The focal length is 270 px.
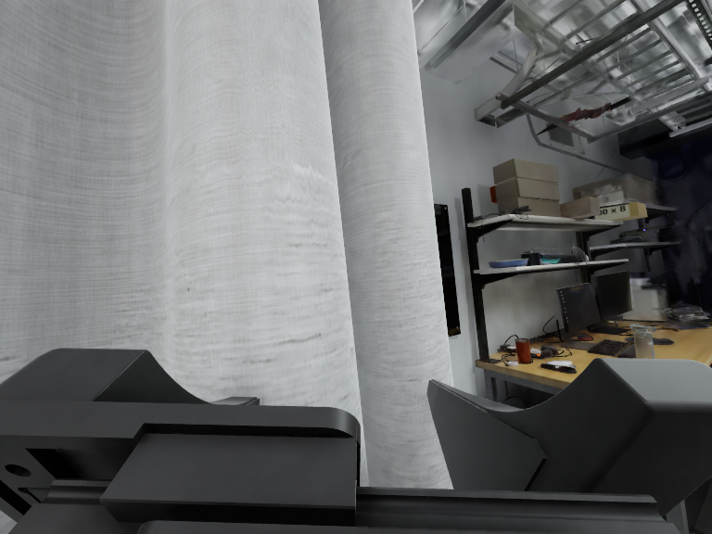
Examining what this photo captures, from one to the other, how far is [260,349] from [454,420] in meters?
0.084

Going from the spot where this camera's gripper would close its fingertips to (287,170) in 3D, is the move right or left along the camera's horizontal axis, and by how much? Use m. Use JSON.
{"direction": "left", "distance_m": 0.032}

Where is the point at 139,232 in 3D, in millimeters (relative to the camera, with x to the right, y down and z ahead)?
(-123, -20, 155)

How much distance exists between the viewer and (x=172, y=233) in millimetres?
125

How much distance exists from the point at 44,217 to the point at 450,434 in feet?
0.734

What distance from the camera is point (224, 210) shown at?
107mm

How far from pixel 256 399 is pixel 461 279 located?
2.017 m

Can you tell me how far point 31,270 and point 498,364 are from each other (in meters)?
2.096

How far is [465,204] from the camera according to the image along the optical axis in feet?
6.288

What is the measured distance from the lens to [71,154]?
0.150 meters

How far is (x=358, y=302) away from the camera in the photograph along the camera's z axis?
0.207 meters

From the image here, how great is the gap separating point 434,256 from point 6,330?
236 mm

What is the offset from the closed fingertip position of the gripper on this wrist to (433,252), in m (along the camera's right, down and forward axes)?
(0.055, -0.077, 0.052)

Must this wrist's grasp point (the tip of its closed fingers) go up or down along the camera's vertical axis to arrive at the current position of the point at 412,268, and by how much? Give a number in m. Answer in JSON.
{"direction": "up", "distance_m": 0.065}

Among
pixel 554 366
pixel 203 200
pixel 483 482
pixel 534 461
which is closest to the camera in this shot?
pixel 534 461

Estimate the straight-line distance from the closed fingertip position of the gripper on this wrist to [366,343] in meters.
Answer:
0.050

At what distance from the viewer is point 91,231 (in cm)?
15.1

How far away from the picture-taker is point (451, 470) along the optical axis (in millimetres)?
118

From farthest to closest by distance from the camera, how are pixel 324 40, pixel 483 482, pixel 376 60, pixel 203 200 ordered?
pixel 324 40, pixel 376 60, pixel 203 200, pixel 483 482

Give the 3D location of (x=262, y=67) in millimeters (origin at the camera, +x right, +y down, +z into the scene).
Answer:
(-39, -83, 114)

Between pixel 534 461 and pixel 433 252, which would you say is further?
pixel 433 252

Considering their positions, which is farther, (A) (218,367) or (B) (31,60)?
(B) (31,60)

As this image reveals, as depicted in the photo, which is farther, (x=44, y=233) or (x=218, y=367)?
(x=44, y=233)

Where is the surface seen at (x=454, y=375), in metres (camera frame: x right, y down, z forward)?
(0.673, 0.736, 1.859)

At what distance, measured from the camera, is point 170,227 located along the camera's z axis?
0.426ft

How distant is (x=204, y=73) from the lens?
11.4 cm
